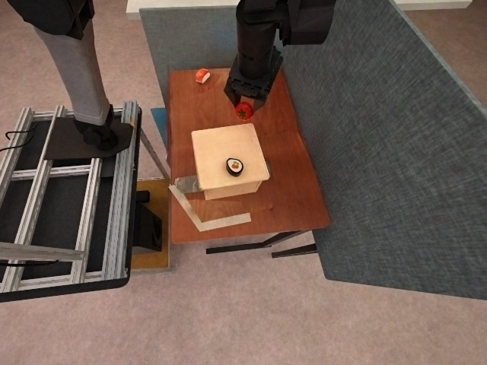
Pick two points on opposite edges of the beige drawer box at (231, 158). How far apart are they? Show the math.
True size ~ 17.5 cm
Edges: (227, 126), (236, 195)
Size in pixels = sqrt((236 - 227)**2 + (195 - 126)**2) = 70 px
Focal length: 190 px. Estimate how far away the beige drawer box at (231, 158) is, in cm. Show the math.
Distance = focal length * true size / size in pixels = 190 * 17.5 / 70 = 47.5 cm
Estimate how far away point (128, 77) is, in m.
1.654
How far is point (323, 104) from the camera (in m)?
0.483
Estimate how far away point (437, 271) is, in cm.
26.2
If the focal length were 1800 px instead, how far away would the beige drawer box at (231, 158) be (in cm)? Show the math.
Distance = focal length * true size / size in pixels = 1800 * 17.5 / 70 = 450.0 cm
